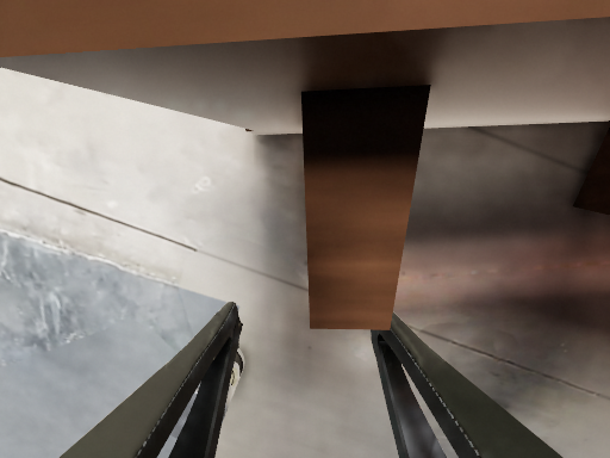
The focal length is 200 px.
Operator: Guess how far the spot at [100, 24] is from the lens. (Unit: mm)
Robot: About 21 millimetres.
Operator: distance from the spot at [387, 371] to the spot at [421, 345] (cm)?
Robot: About 2.4 centimetres.
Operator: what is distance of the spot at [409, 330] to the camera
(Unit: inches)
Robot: Roughly 2.9 inches from the viewpoint.
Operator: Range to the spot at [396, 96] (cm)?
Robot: Roughly 4.0 centimetres from the viewpoint.
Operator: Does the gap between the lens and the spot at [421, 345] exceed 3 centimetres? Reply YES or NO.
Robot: YES
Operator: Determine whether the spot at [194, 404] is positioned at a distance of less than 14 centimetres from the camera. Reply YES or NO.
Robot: YES
